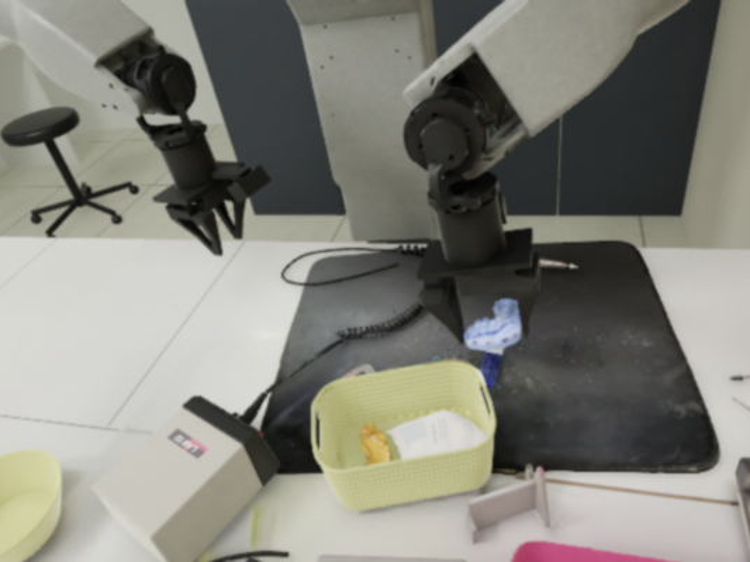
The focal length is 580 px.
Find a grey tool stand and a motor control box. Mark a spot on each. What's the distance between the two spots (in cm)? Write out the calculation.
Grey tool stand: pixel (479, 509), depth ≈ 54.1 cm
Motor control box: pixel (155, 486), depth ≈ 55.5 cm
Gap in the image plane ≈ 30.6 cm
Depth gap = 55.5 − 54.1 = 1.4 cm
Total distance = √(gap in the image plane² + depth gap²) = √(30.6² + 1.4²) = 30.6 cm
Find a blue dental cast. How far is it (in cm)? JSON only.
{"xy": [494, 330], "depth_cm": 57.3}
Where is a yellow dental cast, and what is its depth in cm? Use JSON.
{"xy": [376, 441], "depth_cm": 61.8}
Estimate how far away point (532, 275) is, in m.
0.51
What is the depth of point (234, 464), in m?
0.58
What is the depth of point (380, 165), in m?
0.99
